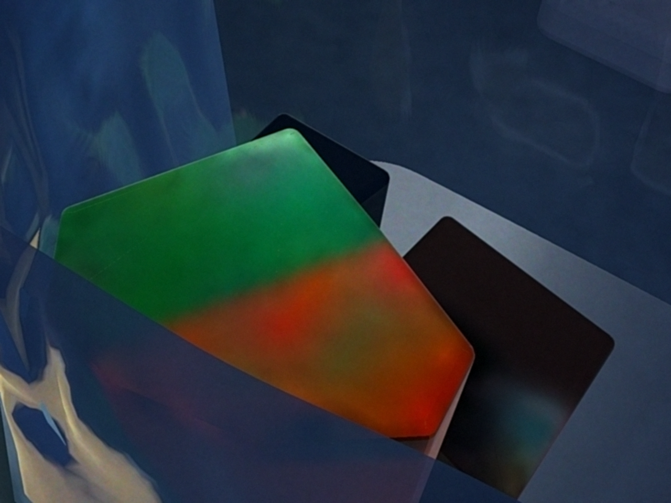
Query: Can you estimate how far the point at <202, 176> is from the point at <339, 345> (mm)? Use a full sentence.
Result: Taking depth into account, the point at <339, 345> and the point at <202, 176> are 52 mm apart.
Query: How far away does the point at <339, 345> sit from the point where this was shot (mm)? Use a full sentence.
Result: The distance between the lens and the point at <339, 345> is 234 mm.
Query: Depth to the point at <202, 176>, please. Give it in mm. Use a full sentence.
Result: The depth of the point at <202, 176> is 254 mm.
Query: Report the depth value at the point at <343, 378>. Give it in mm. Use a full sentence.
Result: The camera sees the point at <343, 378> at a depth of 230 mm.
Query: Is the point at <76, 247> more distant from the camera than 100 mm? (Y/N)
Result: Y
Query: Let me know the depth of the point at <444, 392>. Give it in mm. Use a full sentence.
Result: From the lens, the point at <444, 392> is about 230 mm away.
